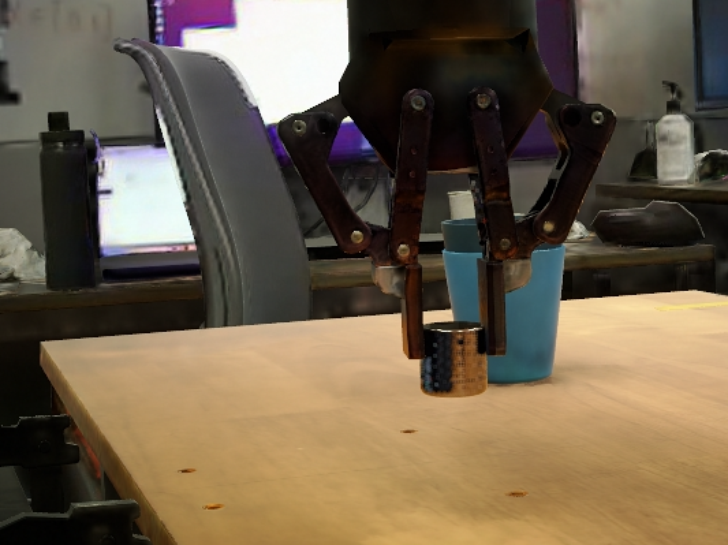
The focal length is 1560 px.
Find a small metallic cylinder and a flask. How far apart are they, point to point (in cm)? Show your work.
Small metallic cylinder: at (455, 365), depth: about 62.0 cm
Flask: at (59, 204), depth: about 232.3 cm
Offset in the image plane: about 58.7 cm
Depth offset = 232.3 - 62.0 = 170.3 cm
Total distance = sqrt(offset in the image plane^2 + depth offset^2) = sqrt(58.7^2 + 170.3^2) = 180.1 cm
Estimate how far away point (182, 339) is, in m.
1.249
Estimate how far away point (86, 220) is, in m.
2.346
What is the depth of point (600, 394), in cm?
92.2
